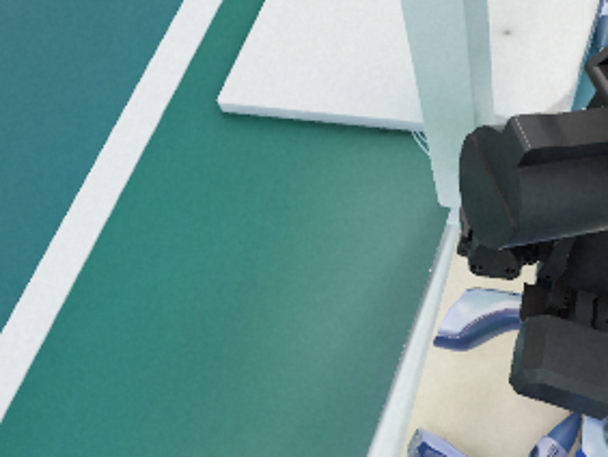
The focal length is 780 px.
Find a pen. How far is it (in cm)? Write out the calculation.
Position in the image: (473, 324)
Edge pixels: (477, 287), (477, 347)
Size in pixels = 347 - 287 = 60 px
Real size ≈ 4.1 cm
Depth = focal length × real size / size in pixels = 780 × 4.1 / 60 = 53.3 cm
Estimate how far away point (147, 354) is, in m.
0.65
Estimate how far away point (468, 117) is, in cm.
53.1
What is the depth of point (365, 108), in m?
0.70
